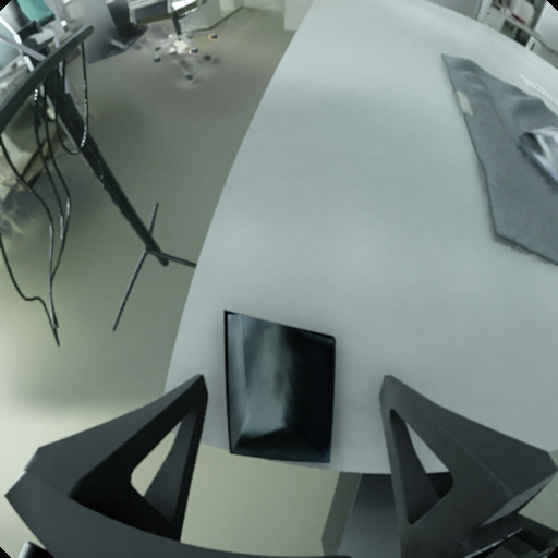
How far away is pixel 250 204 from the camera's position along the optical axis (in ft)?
0.513

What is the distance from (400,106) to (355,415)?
0.811 feet

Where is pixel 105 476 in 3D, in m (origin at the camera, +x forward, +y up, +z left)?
(0.038, -0.044, 0.039)

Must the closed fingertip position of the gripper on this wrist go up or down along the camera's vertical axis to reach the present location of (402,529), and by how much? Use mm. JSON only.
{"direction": "down", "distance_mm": 44}

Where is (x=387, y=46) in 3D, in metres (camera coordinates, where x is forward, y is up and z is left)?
(0.244, 0.317, -0.148)

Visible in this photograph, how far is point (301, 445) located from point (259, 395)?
31 millimetres

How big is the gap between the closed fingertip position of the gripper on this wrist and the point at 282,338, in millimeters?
23

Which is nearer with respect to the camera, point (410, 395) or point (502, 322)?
point (410, 395)

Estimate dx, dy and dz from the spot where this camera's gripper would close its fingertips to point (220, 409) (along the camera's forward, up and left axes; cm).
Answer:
(1.3, -1.8, 3.5)

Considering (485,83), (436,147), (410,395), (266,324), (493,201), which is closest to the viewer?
(410,395)

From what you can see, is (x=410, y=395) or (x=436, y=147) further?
(x=436, y=147)

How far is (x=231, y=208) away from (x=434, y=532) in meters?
0.177

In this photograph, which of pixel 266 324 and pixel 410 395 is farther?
pixel 266 324

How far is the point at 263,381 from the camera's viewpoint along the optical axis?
0.097 m

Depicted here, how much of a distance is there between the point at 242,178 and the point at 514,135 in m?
0.299

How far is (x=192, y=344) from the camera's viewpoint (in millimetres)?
130

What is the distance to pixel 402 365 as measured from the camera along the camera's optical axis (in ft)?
0.399

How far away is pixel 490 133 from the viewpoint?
17.4cm

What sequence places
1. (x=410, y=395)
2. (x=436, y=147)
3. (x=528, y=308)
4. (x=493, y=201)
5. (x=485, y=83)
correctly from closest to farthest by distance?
(x=410, y=395) < (x=528, y=308) < (x=493, y=201) < (x=436, y=147) < (x=485, y=83)

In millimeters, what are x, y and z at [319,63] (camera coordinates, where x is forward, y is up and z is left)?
(218, 230, -44)

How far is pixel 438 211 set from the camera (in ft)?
0.494

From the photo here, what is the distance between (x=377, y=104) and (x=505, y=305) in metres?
0.192

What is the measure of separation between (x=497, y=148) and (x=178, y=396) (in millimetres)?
298

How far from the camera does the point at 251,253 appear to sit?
145 mm

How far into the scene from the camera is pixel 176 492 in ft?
0.228

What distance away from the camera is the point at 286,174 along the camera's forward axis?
6.41 inches

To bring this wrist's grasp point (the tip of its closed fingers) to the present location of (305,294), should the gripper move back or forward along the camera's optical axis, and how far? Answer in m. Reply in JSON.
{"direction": "forward", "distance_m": 0.031}
